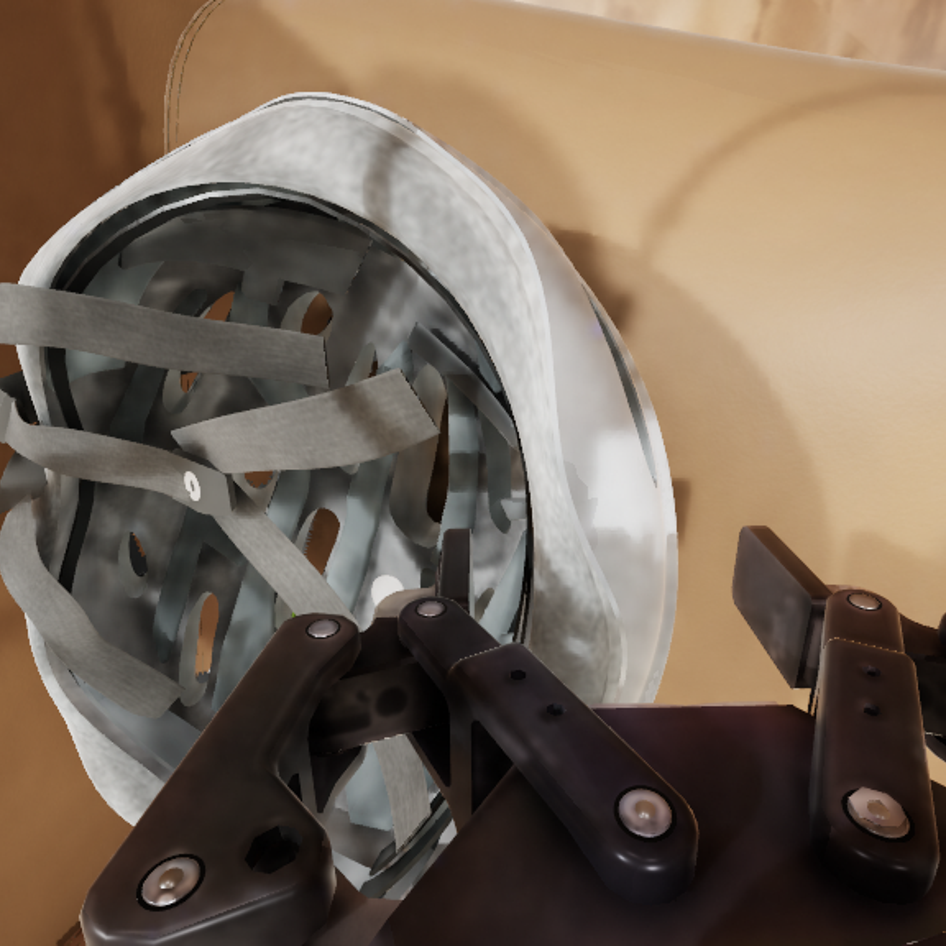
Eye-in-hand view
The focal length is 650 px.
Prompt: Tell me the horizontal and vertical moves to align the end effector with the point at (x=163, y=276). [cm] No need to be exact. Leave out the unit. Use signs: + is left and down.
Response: (+13, -7)

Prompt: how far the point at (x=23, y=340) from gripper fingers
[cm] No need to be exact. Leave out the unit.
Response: 16

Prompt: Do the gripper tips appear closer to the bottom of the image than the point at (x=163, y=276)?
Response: yes

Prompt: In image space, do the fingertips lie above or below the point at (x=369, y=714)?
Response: above

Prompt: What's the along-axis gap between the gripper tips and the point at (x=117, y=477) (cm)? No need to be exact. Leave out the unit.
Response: 3

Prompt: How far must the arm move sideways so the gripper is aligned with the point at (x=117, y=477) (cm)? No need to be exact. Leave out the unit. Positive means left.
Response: +14

